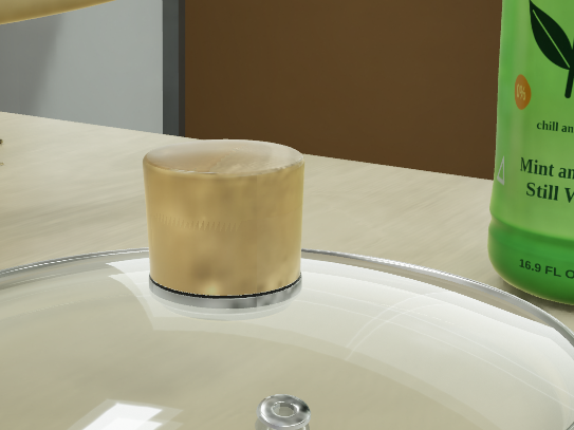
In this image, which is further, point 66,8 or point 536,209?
point 66,8

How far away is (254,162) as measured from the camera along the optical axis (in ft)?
0.952

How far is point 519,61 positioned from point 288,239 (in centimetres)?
11.5

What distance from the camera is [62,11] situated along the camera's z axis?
1.645 feet

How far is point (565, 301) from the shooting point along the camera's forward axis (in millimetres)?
381

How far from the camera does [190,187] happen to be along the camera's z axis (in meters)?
0.285

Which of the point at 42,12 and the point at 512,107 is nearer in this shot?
the point at 512,107

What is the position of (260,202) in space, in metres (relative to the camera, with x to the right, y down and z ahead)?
(-0.006, -0.003, 0.287)

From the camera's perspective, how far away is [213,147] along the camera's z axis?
0.986ft

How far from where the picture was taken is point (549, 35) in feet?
1.199

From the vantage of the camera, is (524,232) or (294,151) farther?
(524,232)

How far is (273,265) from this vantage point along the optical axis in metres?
0.293

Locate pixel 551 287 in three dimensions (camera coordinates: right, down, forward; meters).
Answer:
(0.074, 0.020, 0.380)

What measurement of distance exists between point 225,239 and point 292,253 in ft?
0.058

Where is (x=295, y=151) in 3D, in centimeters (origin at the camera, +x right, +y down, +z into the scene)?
(0.2, -1.4, 30.3)

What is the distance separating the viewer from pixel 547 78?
14.50 inches

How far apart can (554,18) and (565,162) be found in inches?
1.55

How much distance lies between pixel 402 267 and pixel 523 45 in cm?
7.0

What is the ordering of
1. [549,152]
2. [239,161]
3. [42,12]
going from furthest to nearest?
[42,12], [549,152], [239,161]

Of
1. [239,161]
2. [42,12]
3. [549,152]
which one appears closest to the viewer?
[239,161]

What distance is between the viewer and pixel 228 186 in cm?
28.4
